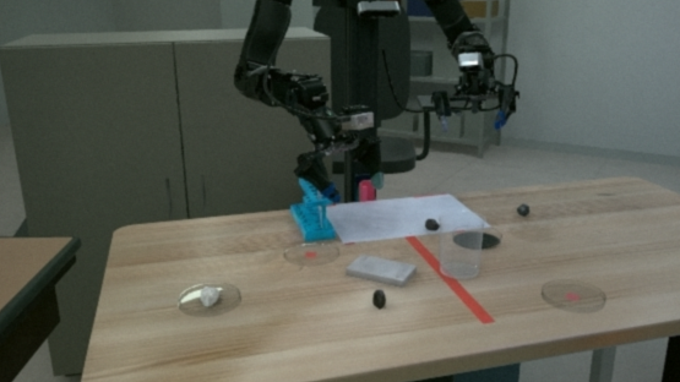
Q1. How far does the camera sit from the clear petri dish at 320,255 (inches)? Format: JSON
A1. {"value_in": 43.9}

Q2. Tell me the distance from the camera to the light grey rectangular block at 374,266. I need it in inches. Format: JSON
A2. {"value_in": 41.1}

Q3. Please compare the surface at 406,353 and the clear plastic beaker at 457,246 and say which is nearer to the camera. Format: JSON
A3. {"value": "surface at 406,353"}

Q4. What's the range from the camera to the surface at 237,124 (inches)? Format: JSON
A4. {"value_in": 73.7}

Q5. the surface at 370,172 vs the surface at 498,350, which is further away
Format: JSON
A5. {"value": "surface at 370,172"}

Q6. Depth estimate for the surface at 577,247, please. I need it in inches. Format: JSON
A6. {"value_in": 44.8}

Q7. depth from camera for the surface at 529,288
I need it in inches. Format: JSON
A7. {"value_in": 39.1}

